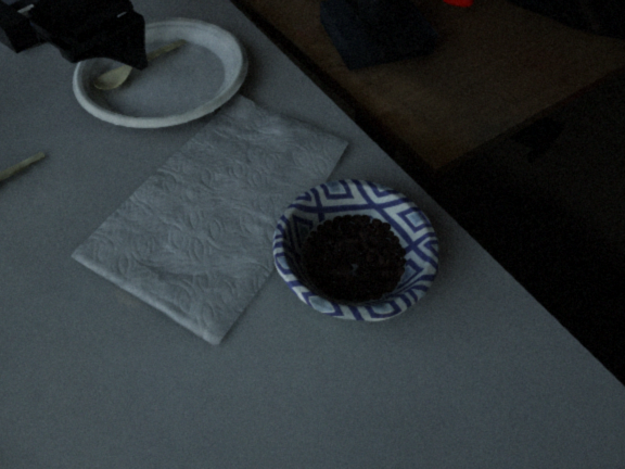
front-most of the beige spoon located at (111, 81), the surface at (511, 38) = beige spoon located at (111, 81)
distance from the beige spoon located at (111, 81) to the patterned paper bowl located at (287, 260) (millimeters) = 372
range the white paper towel located at (193, 242) to the surface at (65, 290) (millimeters) = 127
farther target (the patterned paper bowl located at (287, 260), the surface at (347, 81)) = surface at (347, 81)
